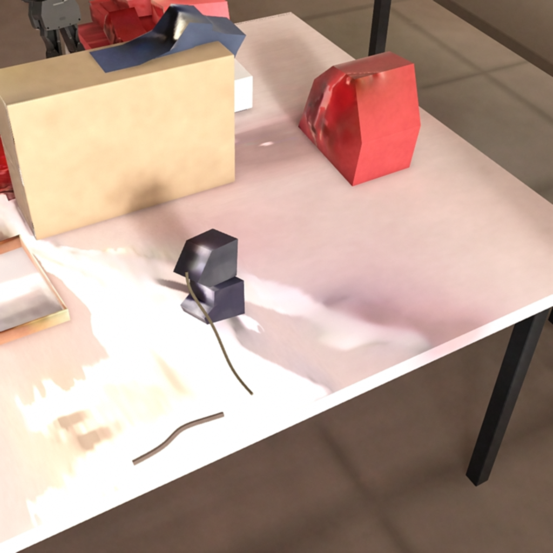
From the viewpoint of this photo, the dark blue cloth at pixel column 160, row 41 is 4.5 feet away.
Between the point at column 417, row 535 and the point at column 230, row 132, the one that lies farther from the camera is the point at column 417, row 535.
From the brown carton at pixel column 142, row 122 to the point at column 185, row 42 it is 0.5 feet.
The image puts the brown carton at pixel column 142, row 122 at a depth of 4.5 feet.
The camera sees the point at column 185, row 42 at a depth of 4.5 feet.
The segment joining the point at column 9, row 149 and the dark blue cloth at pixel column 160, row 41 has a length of 1.0 feet.
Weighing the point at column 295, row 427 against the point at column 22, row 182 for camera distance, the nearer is the point at column 22, row 182.
